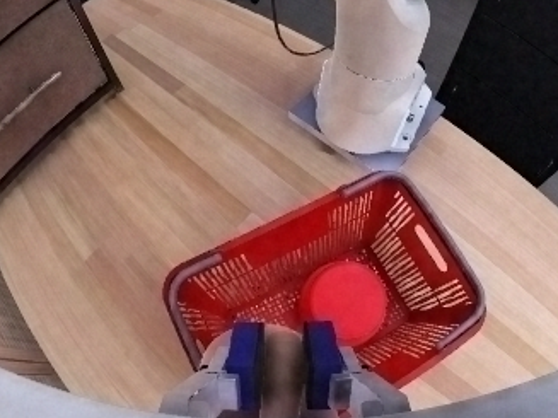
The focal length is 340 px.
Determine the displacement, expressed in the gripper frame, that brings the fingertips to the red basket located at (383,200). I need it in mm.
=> Right 117 mm / up 24 mm / forward 253 mm
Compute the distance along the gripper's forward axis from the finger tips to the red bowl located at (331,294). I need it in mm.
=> ~243 mm
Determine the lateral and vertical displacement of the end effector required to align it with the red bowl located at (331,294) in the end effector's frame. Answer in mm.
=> Right 57 mm / down 87 mm
